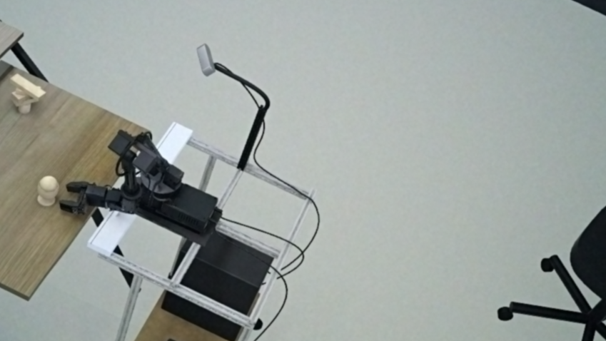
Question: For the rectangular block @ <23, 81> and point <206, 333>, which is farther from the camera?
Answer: Point <206, 333>

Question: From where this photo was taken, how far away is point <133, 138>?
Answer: Roughly 1.97 m

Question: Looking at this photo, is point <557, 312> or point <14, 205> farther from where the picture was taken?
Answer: Point <557, 312>

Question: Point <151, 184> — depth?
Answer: Roughly 2.22 m

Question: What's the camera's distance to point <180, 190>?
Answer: Roughly 2.29 m

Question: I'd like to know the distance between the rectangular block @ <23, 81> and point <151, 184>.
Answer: Roughly 0.45 m

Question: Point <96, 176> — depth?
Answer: Roughly 2.30 m

